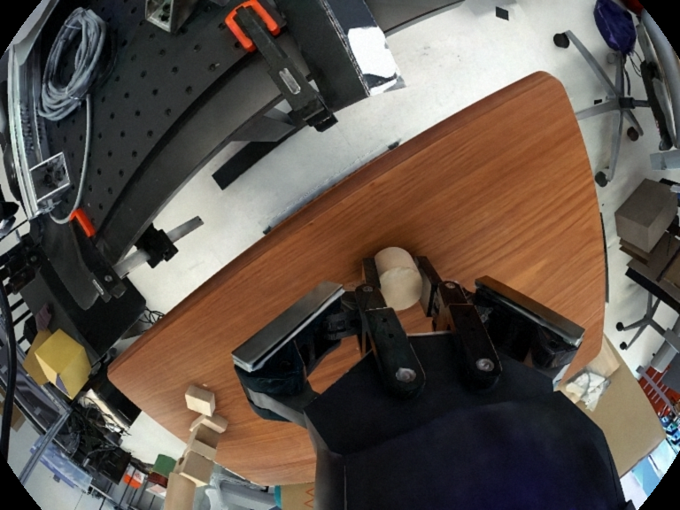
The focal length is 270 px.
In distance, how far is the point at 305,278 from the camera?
181 mm

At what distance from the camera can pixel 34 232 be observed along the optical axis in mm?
210

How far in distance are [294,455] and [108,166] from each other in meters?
0.399

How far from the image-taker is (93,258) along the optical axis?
7.85 inches

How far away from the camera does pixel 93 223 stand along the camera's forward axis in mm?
203

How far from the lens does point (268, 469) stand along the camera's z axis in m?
0.316

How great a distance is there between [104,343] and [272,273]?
1.158 m

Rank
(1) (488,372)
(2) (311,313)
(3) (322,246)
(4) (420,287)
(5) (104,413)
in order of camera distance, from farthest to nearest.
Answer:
1. (5) (104,413)
2. (3) (322,246)
3. (4) (420,287)
4. (2) (311,313)
5. (1) (488,372)

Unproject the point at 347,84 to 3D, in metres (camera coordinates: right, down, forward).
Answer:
(0.005, -0.117, 0.160)

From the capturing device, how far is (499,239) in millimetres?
167

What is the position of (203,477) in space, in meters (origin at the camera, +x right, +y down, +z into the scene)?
(-0.137, 0.224, 0.181)

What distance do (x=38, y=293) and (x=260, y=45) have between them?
55.36 inches

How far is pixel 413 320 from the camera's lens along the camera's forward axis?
0.193 metres

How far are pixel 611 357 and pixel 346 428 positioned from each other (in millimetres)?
409

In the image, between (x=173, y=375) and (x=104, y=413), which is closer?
(x=173, y=375)

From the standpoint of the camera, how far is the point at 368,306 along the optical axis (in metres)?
0.110

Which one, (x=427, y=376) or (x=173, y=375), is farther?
(x=173, y=375)
